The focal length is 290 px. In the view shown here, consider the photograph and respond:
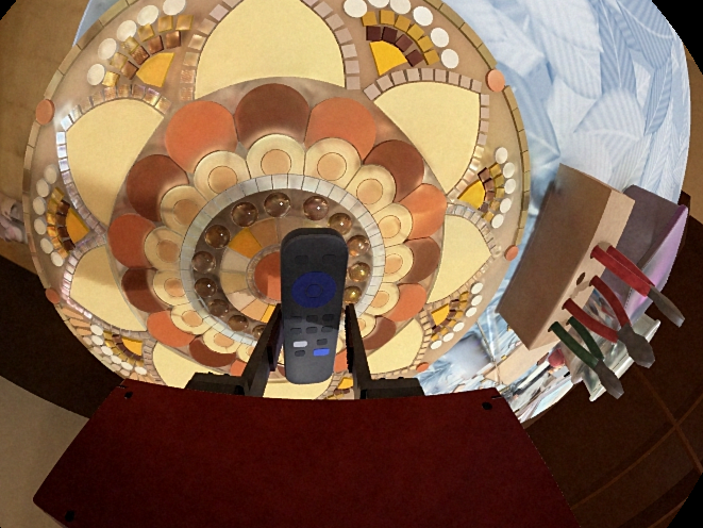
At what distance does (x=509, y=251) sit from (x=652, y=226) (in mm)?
252

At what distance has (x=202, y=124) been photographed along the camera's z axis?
149 mm

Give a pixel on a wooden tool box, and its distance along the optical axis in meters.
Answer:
(570, 204), 0.241 meters

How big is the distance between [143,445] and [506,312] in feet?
1.280

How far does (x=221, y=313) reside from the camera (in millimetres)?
227

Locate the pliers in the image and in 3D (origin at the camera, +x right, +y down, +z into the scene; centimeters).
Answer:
(636,350), at (28.9, 8.2, 18.0)

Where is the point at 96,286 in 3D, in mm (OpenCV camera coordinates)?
(-222, 18, 181)

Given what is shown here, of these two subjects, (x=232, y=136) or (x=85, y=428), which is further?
(x=232, y=136)

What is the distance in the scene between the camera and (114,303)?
195 mm

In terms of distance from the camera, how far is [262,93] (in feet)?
0.493

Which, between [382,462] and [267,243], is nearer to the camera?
[382,462]

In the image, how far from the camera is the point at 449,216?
23.5cm

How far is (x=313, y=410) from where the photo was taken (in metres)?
0.092

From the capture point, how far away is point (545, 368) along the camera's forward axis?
21.95 inches

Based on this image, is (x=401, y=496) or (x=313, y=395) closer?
(x=401, y=496)

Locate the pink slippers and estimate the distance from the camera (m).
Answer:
[15, 205], 0.579 m

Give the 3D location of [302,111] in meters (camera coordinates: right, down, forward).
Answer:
(-0.030, -0.097, 0.163)

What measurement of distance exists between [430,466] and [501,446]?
26mm

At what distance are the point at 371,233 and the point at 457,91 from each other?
5.15 inches

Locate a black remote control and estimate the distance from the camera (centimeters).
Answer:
(315,314), 18.9 centimeters

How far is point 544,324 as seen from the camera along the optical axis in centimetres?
27.9
